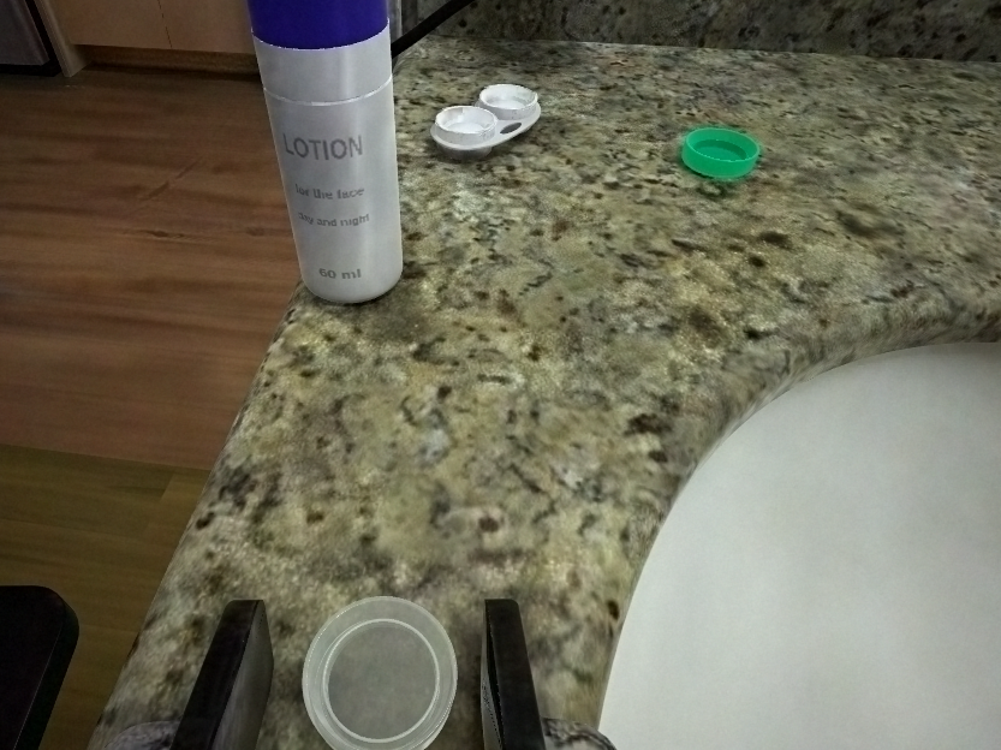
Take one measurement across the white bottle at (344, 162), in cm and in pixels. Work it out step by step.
True size ≈ 3.5 cm
Endpoints: (279, 166), (396, 159)
Size in pixels = sqrt((396 - 279)^2 + (166 - 159)^2) = 117 px
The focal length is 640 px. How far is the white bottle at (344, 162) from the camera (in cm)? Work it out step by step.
Distance from the camera = focal length * true size / size in pixels = 640 * 3.5 / 117 = 19.1 cm
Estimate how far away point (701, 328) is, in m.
0.211
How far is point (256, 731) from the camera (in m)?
0.123
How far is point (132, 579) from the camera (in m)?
1.036
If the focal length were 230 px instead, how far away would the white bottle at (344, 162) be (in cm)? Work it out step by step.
Distance from the camera = focal length * true size / size in pixels = 230 * 3.5 / 117 = 6.9 cm
